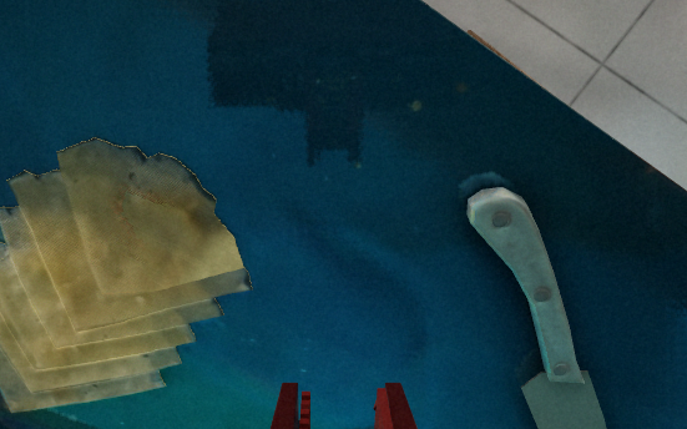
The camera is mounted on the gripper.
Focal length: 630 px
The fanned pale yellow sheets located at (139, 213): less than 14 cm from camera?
no
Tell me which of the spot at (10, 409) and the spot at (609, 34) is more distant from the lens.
spot at (609, 34)
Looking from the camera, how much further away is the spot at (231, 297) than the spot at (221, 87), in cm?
3.7
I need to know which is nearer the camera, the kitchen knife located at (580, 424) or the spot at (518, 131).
spot at (518, 131)
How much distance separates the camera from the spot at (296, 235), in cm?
24.6
